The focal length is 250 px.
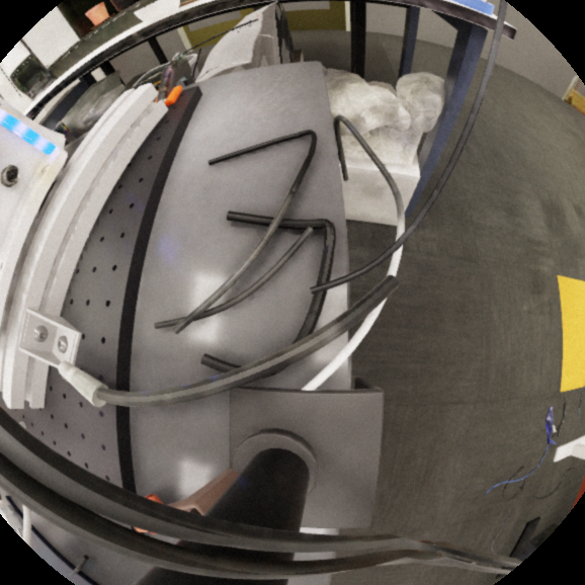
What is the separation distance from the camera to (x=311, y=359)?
0.126m

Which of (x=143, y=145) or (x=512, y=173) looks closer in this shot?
(x=143, y=145)

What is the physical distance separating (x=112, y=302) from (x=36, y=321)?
7.6 cm

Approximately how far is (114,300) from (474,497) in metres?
1.381

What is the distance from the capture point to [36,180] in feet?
0.337

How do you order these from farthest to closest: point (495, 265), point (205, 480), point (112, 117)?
1. point (495, 265)
2. point (112, 117)
3. point (205, 480)

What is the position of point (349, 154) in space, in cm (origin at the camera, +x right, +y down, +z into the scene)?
(18.2, -43.1, 68.7)

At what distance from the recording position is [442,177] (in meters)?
0.079

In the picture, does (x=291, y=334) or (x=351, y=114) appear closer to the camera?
(x=291, y=334)

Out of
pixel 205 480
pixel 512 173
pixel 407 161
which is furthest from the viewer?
pixel 512 173

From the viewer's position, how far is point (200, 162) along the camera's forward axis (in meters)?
0.173

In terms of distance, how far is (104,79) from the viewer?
630 millimetres

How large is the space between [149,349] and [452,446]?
110.4 cm

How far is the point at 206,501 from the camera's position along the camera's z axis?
7.5 centimetres

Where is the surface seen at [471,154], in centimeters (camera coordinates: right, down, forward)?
(105.2, -79.6, 104.1)

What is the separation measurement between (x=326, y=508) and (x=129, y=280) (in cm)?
18.0

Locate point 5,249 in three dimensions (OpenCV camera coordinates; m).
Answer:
(-0.204, -0.030, 0.090)

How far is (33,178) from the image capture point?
0.103m

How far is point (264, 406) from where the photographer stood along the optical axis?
0.114 meters

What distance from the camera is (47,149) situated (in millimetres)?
104

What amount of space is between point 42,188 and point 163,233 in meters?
0.108

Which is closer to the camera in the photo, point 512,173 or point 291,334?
point 291,334

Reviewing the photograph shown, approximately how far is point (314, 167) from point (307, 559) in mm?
260
